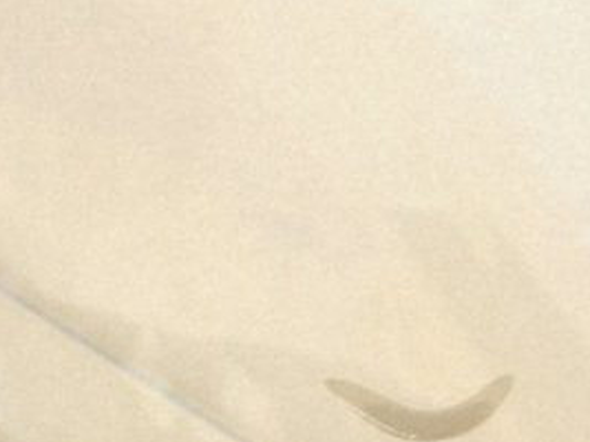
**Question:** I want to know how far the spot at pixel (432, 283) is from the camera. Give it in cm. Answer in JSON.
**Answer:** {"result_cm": 72.6}

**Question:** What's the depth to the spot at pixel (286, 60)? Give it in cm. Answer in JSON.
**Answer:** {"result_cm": 74.7}

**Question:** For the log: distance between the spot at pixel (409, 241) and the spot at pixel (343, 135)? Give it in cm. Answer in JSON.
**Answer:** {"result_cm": 2.3}

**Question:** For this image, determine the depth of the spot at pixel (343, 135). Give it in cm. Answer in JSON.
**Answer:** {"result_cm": 74.0}

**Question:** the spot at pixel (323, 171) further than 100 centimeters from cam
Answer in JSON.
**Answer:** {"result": false}

